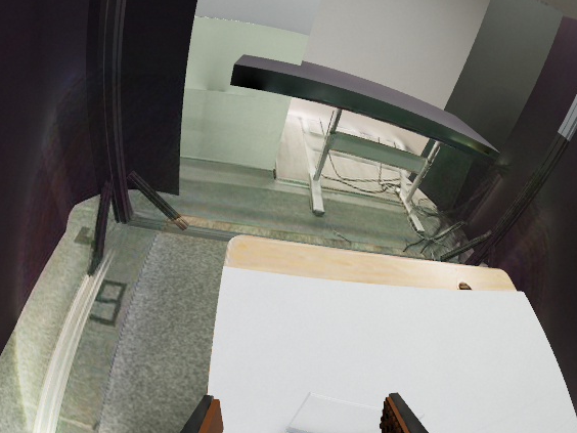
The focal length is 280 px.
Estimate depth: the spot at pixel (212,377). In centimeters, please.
The spot at pixel (212,377) sits about 29.8 centimeters away.

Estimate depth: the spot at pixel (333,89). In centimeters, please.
The spot at pixel (333,89) sits about 115.6 centimeters away.

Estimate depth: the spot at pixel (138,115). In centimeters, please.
The spot at pixel (138,115) sits about 99.1 centimeters away.

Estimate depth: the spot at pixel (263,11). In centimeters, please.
The spot at pixel (263,11) sits about 117.5 centimeters away.

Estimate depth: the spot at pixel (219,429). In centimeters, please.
The spot at pixel (219,429) sits about 9.8 centimeters away.

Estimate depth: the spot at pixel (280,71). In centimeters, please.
The spot at pixel (280,71) sits about 113.1 centimeters away.

